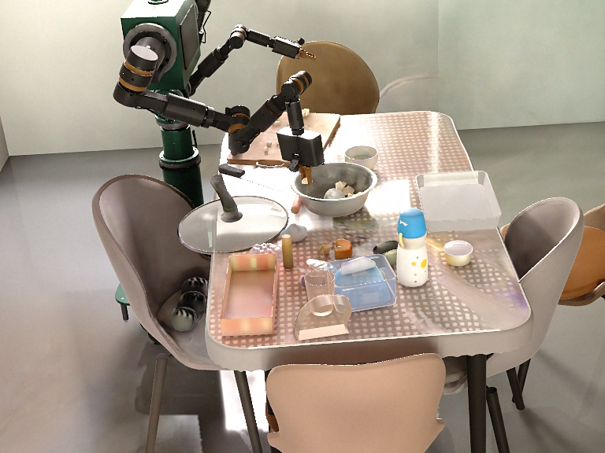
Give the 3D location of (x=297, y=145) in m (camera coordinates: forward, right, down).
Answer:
(2.963, -0.015, -0.232)

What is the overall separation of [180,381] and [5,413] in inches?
23.48

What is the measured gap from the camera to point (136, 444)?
3327mm

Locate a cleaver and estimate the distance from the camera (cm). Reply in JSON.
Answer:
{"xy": [258, 176], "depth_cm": 328.0}

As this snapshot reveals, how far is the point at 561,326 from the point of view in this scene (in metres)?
3.746

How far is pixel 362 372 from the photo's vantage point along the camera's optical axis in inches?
87.58

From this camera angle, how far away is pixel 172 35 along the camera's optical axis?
3.184 meters

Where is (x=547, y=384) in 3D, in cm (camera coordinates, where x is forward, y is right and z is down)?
(346.2, 81.3, 52.8)

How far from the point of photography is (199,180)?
3614 millimetres

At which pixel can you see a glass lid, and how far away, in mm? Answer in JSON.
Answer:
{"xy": [213, 224], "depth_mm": 2999}

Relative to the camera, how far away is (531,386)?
346.0 cm

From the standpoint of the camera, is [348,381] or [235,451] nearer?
[348,381]

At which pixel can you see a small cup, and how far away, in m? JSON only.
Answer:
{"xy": [457, 249], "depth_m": 2.740}

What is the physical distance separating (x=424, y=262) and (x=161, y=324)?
0.906 metres

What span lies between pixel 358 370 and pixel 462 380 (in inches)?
27.24

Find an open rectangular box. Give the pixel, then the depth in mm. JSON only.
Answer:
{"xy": [258, 307], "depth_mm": 2635}

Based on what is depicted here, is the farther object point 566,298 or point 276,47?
point 276,47

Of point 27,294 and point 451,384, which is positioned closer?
point 451,384

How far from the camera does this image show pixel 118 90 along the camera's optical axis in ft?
9.916

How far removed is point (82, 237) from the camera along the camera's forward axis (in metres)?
4.553

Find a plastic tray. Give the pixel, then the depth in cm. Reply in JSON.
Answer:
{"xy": [458, 212], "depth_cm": 300.7}

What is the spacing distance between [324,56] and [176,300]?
1341 mm
